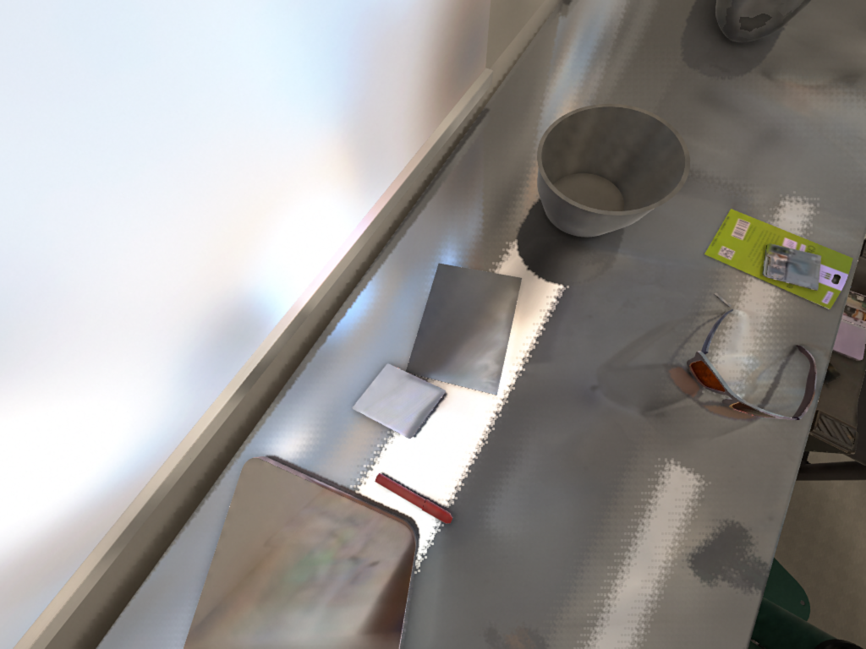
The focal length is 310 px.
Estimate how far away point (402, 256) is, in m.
0.620
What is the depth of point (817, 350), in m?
0.483
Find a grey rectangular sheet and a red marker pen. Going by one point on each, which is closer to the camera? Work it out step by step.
Grey rectangular sheet: pixel (466, 329), depth ≈ 55.4 cm
Red marker pen: pixel (413, 499), depth ≈ 46.6 cm
Comparison: 46.6 < 55.4
Closer: red marker pen
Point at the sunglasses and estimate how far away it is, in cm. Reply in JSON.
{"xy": [701, 373], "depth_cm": 47.3}
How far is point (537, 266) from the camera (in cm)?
58.1
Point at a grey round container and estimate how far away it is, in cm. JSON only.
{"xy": [608, 164], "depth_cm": 59.8}
